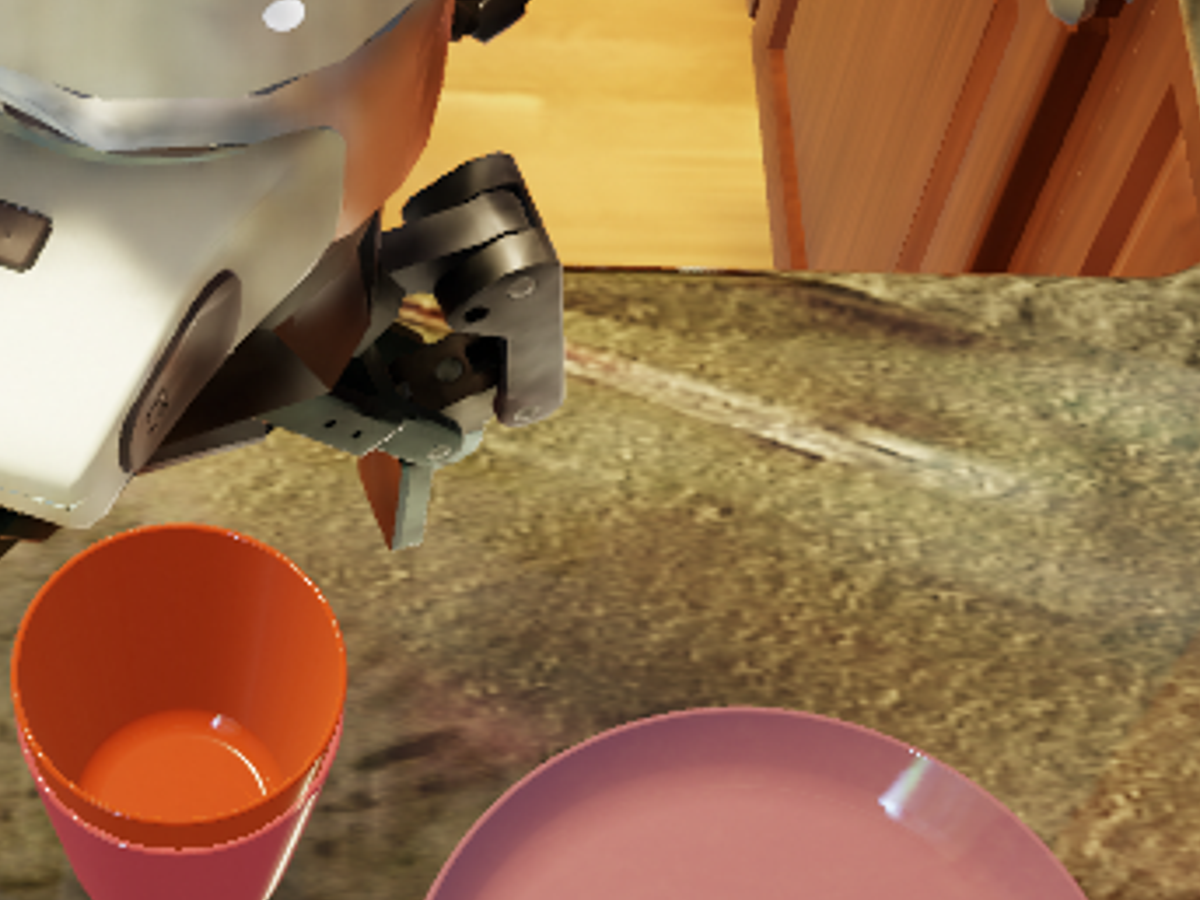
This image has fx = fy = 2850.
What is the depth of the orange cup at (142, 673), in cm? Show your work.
Actual span ≈ 7.7 cm
Opposite edges: (18, 632), (331, 737)
Span in pixels = √((331 - 18)² + (737 - 632)²) = 330 px
Distance from the camera = focal length · actual span / span in pixels = 2850 · 7.7 / 330 = 66.5 cm
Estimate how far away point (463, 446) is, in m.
0.58
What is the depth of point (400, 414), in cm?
54.7
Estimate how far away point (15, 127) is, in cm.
40.4
